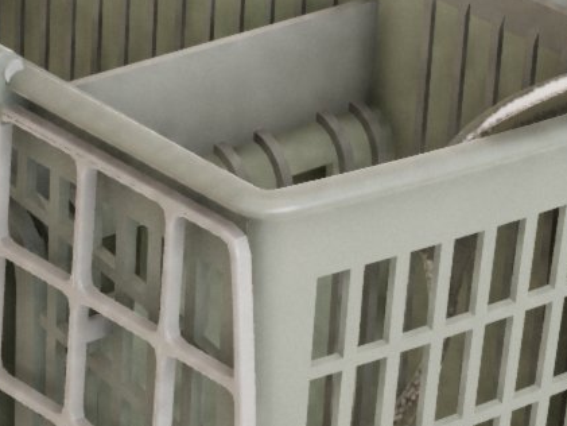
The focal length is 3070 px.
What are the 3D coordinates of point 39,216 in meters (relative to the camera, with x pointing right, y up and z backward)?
(-0.032, 0.000, -0.405)

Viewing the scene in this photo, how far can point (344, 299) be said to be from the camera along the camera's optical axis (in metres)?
0.382

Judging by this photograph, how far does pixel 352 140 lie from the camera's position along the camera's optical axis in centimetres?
45.0

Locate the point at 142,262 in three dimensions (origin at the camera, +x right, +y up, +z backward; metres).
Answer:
(-0.020, -0.007, -0.429)

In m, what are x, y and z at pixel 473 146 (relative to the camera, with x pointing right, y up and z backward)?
(0.024, 0.008, -0.381)

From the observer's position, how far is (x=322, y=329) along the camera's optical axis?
45.9cm

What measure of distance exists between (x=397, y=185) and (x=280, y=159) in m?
0.068

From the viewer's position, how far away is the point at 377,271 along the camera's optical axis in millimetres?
460

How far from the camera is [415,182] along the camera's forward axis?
14.76 inches

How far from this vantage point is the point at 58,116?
395 millimetres

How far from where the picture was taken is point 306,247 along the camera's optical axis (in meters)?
0.373

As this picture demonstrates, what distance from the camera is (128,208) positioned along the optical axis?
1.274 feet

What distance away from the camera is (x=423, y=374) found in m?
0.397
